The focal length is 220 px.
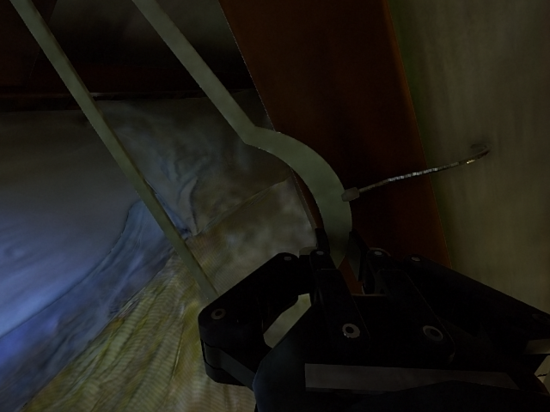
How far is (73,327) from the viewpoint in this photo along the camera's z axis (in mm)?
481

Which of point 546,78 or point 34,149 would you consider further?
point 34,149

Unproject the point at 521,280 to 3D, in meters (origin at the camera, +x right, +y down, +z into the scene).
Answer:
(0.191, 0.057, 0.150)

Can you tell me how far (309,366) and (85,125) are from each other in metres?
0.75

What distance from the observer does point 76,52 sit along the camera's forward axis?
23.46 inches

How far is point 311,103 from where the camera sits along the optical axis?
0.492ft

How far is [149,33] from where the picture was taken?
632 millimetres

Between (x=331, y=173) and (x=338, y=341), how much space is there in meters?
0.10

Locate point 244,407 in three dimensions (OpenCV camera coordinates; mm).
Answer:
(-101, 721, 793)

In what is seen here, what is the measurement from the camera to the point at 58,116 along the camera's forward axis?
558mm

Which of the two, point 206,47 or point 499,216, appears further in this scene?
point 206,47

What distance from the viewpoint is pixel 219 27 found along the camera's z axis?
0.73 m

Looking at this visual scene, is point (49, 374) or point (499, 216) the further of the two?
point (49, 374)

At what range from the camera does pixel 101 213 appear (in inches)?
24.02

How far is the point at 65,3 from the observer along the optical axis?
1.502 feet

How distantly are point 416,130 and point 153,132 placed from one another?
648 millimetres

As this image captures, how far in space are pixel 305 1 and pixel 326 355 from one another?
0.18 meters
